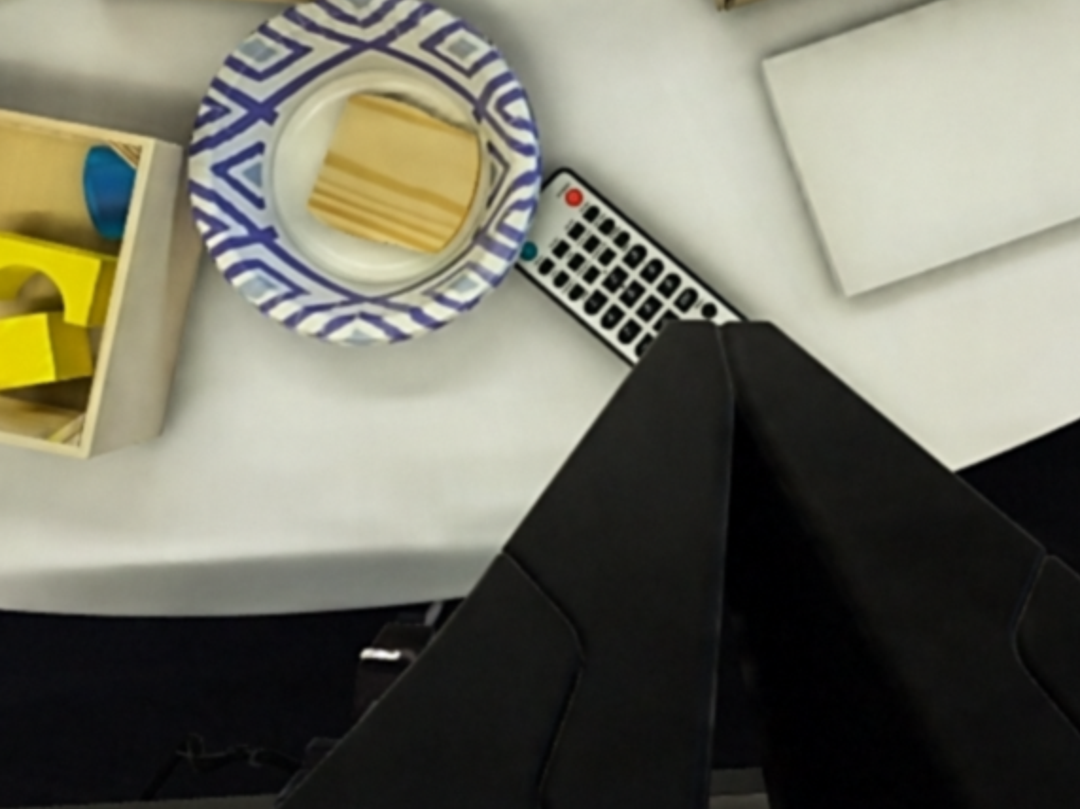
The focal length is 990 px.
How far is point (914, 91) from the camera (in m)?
0.445
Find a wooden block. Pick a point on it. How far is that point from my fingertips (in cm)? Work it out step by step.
Where the fingertips would meet: at (711, 377), depth ≈ 8.2 cm
Wooden block: at (383, 157), depth ≈ 44.7 cm
Ahead = object depth − fingertip depth = 44.7 − 8.2 = 36.5 cm
Right of the fingertips ≈ -11.9 cm
Down from the fingertips ≈ -5.9 cm
Distance = √(ahead² + right² + down²) = √(36.5² + (-11.9)² + (-5.9)²) = 38.8 cm
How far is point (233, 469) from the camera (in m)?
0.456
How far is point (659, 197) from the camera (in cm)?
45.7
